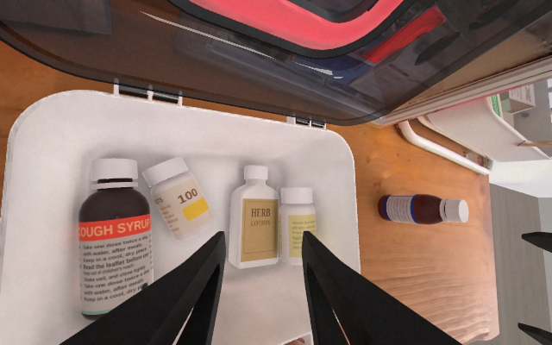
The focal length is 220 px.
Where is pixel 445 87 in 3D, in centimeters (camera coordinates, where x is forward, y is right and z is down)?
(31.0, 23.5, -11.8)

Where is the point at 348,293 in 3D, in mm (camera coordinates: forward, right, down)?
(60, 19, 33)

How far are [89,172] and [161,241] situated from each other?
8.5 cm

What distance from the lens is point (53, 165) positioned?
5.05 inches

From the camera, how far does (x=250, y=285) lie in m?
0.23

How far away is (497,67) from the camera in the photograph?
264mm

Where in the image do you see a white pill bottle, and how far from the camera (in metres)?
[178,201], 0.187 metres

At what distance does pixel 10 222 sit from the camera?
0.10m

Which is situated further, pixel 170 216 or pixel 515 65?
pixel 515 65

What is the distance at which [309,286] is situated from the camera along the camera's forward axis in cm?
9.7

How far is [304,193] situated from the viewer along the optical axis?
0.732ft

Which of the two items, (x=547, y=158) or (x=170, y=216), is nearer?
(x=170, y=216)

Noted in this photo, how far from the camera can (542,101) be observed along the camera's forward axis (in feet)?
1.78

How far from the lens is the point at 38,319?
0.12m

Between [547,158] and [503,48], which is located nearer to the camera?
[503,48]

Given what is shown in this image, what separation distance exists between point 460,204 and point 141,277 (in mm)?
359

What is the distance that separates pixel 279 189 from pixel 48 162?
0.19 m

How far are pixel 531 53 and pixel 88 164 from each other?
447 millimetres

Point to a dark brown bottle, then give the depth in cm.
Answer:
(109,284), 15.3 cm
